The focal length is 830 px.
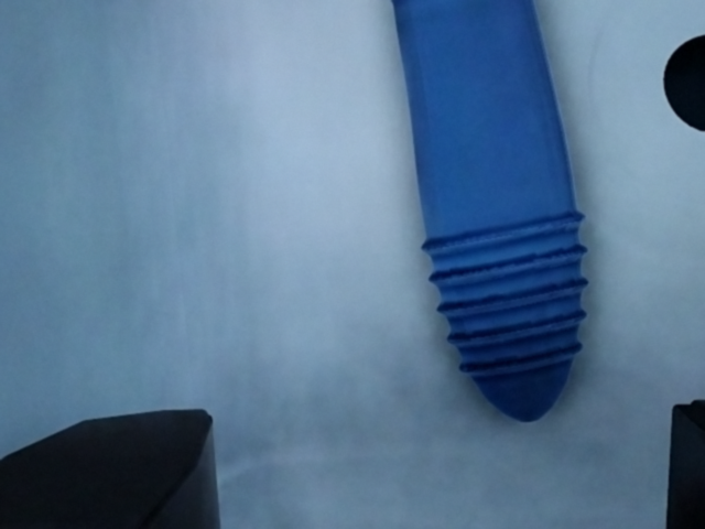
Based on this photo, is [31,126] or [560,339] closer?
[31,126]

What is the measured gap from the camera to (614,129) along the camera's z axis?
0.450 feet

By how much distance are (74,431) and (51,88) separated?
0.188 ft

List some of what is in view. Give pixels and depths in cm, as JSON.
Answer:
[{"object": "blue handled fork", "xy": [463, 86], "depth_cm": 11.8}]

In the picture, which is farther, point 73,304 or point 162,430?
point 73,304

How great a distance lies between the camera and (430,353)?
0.458ft

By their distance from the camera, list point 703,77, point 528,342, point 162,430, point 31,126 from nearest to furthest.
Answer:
point 162,430
point 31,126
point 528,342
point 703,77

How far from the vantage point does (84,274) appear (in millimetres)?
111

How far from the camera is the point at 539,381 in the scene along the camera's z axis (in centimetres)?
12.7

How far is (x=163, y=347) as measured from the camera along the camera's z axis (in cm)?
13.1

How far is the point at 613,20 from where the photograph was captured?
0.137m

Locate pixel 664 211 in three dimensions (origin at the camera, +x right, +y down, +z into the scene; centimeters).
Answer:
(5.2, -0.9, 13.8)

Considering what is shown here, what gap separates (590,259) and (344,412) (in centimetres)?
4.9

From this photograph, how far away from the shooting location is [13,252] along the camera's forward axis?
0.318ft

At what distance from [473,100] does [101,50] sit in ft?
0.179

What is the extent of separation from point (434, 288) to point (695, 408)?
0.069m

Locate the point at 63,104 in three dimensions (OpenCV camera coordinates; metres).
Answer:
(-0.038, -0.021, 0.110)

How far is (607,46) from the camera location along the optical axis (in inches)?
5.39
